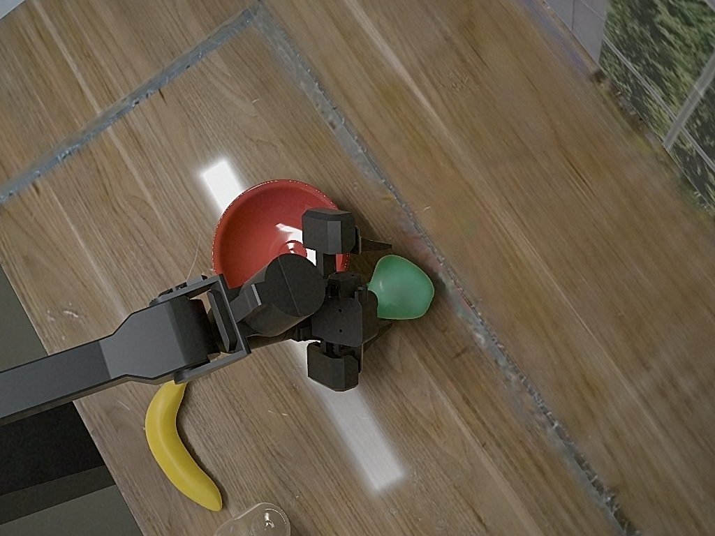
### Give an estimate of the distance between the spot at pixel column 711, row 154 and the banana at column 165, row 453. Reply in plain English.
Roughly 65.6 cm in a straight line.

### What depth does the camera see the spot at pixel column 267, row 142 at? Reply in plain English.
87.8 cm or so.

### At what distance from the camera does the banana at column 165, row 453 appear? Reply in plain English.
Looks like 82.5 cm.

